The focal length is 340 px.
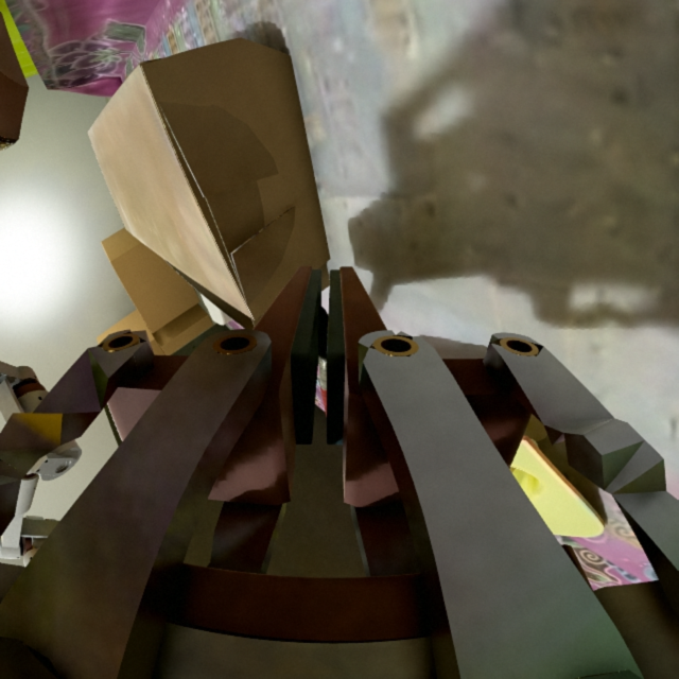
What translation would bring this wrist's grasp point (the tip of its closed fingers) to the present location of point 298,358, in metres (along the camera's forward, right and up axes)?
(-0.056, -0.002, -0.016)

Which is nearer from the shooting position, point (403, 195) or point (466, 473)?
point (466, 473)

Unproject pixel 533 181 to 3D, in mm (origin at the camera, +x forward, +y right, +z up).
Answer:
(62, 43, 35)

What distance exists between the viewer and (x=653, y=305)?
0.05 metres

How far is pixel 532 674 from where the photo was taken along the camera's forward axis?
0.9cm

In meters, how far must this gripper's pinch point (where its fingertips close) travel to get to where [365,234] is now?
0.03

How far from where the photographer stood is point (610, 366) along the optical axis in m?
0.07

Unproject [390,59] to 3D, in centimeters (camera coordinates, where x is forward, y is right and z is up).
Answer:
(6.5, 1.3, 7.1)

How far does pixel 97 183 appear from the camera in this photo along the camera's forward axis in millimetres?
1295

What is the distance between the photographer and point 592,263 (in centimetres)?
6.1

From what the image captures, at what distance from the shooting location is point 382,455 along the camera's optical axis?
0.149ft

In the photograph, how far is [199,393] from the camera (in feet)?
0.11

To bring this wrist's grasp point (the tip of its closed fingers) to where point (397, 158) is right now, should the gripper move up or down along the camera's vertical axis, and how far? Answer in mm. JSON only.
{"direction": "up", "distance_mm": 38}

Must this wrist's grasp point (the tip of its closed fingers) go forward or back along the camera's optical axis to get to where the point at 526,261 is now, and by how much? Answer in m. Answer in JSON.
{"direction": "back", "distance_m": 0.034}

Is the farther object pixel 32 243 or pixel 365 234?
pixel 32 243

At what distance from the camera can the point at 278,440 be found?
4.5 centimetres

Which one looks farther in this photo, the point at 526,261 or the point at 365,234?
the point at 365,234

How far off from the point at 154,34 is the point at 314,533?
36.6 cm

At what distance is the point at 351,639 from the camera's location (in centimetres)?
1.6

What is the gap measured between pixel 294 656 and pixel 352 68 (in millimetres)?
113

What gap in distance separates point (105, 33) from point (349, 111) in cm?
21.1

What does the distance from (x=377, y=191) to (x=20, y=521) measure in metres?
0.67

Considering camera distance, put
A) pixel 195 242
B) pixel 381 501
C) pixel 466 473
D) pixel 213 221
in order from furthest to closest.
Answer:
pixel 195 242, pixel 213 221, pixel 381 501, pixel 466 473

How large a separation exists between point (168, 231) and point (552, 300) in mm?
155

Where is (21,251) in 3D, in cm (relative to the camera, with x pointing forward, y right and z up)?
(114.4, -159.3, 43.9)

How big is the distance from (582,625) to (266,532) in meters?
0.04

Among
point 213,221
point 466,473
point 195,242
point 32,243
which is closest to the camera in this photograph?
point 466,473
